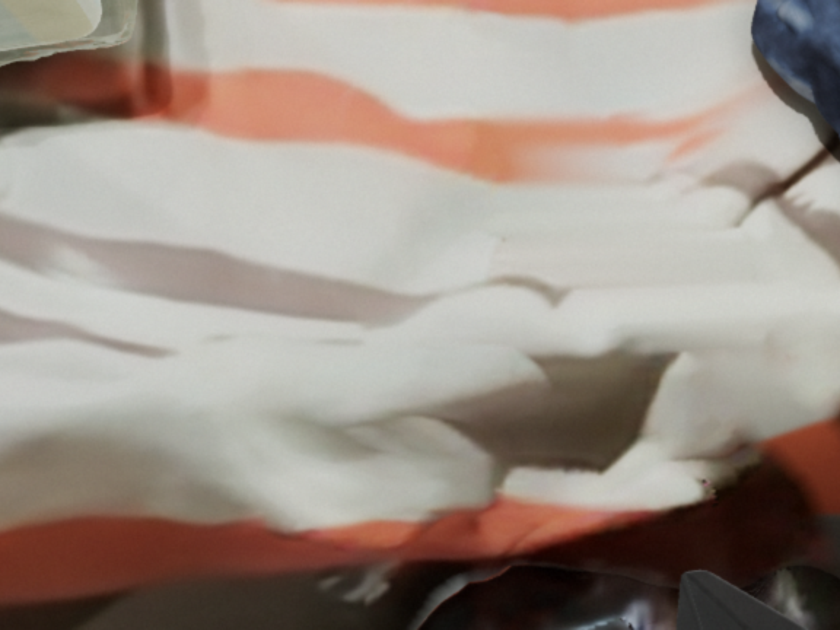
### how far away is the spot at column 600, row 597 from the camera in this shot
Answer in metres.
0.29 meters

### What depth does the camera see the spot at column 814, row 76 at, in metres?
0.25 meters

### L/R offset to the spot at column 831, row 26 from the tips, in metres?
right: 0.13 meters

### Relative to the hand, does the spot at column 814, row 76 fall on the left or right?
right

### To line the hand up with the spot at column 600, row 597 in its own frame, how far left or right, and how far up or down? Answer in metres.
right: 0.08 meters, down: 0.12 meters

